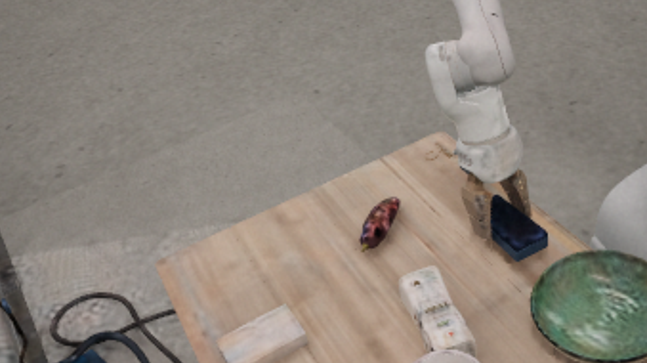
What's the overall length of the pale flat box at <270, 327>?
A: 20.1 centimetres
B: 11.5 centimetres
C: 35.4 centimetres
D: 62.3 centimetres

B: 11.5 centimetres

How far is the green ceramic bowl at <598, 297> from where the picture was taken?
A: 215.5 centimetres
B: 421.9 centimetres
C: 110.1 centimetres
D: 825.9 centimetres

C: 110.1 centimetres

